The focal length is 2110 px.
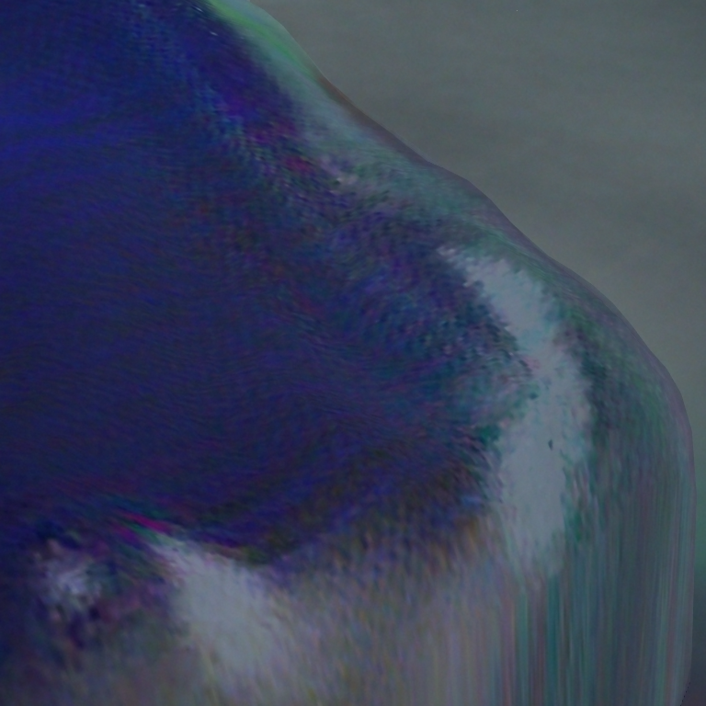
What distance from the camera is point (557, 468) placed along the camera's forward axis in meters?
0.540

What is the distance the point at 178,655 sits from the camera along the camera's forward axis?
417mm

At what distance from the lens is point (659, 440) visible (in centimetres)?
58.3

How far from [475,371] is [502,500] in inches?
1.69

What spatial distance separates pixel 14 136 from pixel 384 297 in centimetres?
10.8

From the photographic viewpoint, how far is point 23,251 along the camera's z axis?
505 millimetres

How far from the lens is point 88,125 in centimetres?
57.6

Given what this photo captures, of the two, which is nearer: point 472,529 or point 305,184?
point 472,529

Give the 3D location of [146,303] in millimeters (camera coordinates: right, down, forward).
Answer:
(-51, -12, 520)

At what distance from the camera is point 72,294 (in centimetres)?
50.0

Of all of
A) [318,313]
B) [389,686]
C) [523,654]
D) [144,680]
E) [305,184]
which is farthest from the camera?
[305,184]

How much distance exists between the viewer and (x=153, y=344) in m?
0.505

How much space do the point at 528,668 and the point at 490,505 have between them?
46 mm

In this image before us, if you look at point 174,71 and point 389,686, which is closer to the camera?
point 389,686

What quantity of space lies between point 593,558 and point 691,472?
71mm

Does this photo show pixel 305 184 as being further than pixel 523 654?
Yes

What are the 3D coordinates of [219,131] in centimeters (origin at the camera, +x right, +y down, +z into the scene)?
(-3.8, -6.3, 60.1)

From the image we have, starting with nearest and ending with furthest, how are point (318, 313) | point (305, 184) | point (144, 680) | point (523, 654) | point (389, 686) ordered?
1. point (144, 680)
2. point (389, 686)
3. point (523, 654)
4. point (318, 313)
5. point (305, 184)

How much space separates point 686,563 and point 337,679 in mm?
183

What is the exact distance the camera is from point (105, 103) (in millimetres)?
587

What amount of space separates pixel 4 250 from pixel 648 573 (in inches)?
7.96

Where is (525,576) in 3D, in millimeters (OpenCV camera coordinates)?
(43, 55, 522)

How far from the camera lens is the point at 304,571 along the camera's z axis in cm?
46.1
